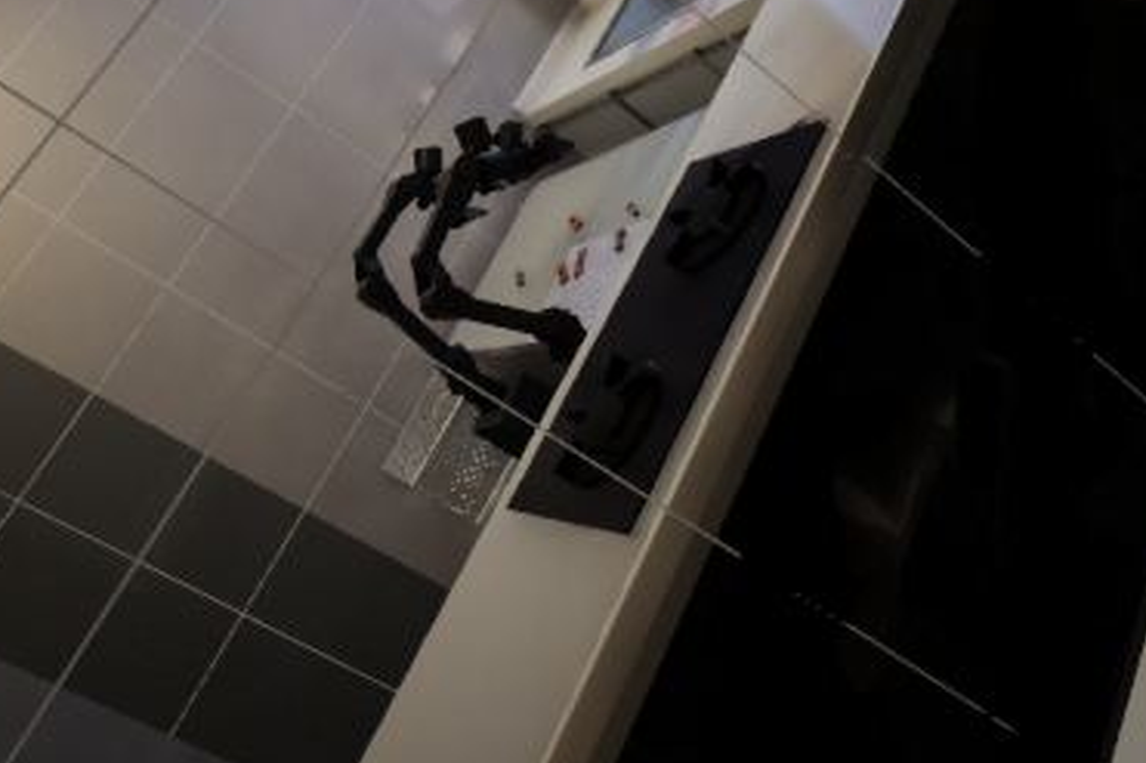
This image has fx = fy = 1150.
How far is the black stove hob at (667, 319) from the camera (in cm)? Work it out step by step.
Real span ≈ 71.9 cm
Edge pixels: (567, 521), (758, 139)
Span in pixels = √((758 − 567)² + (521 − 139)²) = 427 px
Depth = focal length × real span ÷ span in pixels = 1150 × 71.9 ÷ 427 = 193.6 cm
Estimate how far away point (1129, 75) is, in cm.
222.9
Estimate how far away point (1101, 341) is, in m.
1.915
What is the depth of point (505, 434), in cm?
261.4
